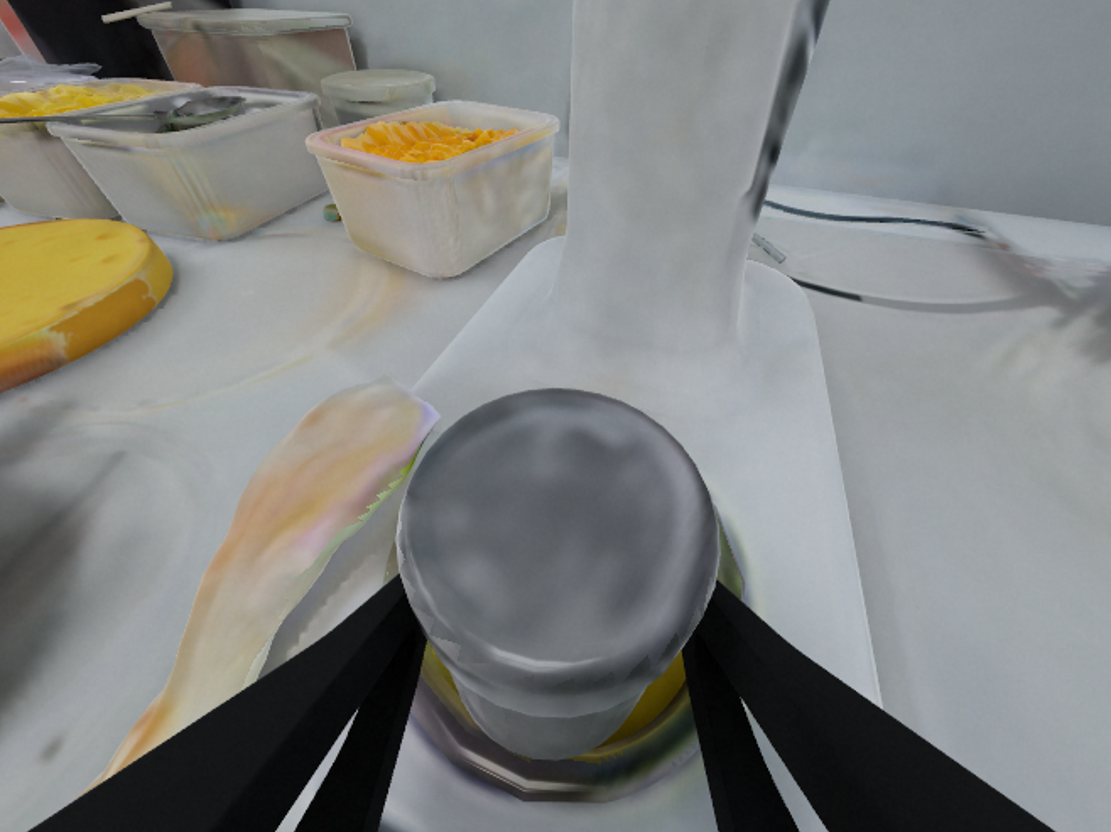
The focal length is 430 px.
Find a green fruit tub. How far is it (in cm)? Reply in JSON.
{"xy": [223, 189], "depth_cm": 42.3}
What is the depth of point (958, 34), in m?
0.464
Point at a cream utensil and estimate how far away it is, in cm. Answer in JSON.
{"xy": [380, 414], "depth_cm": 16.7}
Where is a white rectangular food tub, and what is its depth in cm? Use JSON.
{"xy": [475, 188], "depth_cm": 36.9}
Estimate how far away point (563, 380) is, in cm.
23.9
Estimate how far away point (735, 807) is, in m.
0.071
